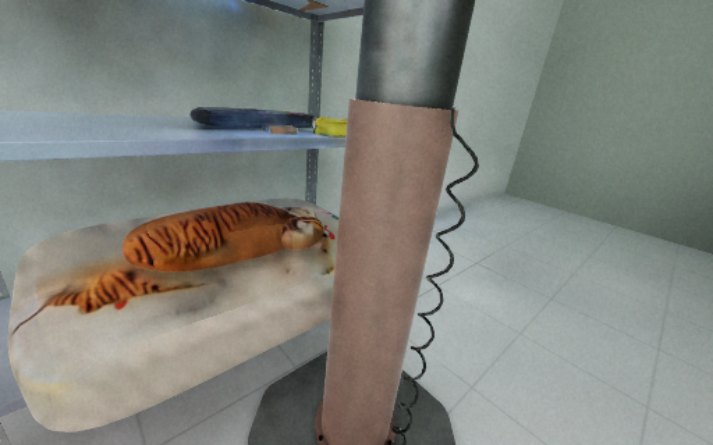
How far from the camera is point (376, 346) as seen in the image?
0.580 metres

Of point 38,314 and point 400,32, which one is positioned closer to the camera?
point 400,32

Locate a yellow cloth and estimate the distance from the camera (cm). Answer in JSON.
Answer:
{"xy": [334, 128], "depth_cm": 90.0}

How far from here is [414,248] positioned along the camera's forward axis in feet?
1.673

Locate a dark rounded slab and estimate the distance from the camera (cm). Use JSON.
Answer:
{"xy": [241, 121], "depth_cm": 84.3}

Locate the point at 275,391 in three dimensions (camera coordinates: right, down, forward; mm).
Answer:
(-232, 481, 862)

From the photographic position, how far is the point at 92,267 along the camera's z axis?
24.05 inches

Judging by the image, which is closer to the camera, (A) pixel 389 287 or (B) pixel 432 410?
(A) pixel 389 287

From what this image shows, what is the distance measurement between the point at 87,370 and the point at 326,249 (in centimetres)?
52.7

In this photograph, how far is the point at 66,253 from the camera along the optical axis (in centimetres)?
65.1

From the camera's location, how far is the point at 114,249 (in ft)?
2.226

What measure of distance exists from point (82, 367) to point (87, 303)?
4.36 inches

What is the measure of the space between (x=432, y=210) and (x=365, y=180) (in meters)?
0.126

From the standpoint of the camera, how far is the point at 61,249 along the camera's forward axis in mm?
665

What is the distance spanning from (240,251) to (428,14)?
54.6cm

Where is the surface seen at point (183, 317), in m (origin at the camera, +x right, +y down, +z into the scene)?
(-0.334, 0.184, 0.584)

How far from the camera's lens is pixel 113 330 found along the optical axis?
524mm

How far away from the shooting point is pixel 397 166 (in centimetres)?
44.5

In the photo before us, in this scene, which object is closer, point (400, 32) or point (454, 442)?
point (400, 32)
